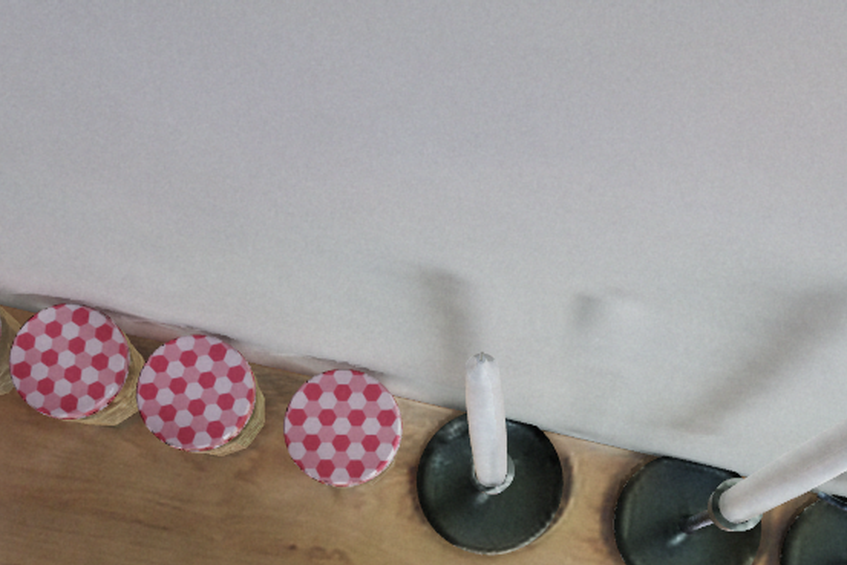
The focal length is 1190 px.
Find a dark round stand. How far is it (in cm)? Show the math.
Location: (697, 541)
Edges: (614, 513), (757, 546)
Span in the image = √((757 - 614)² + (546 - 513)²) = 147 px
Physical span ≈ 11.7 cm
Distance from the camera = focal length · physical span / span in the image = 1190 · 11.7 / 147 = 94.7 cm
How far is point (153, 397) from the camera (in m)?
0.874
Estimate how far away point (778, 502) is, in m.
0.648
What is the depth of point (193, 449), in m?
0.871
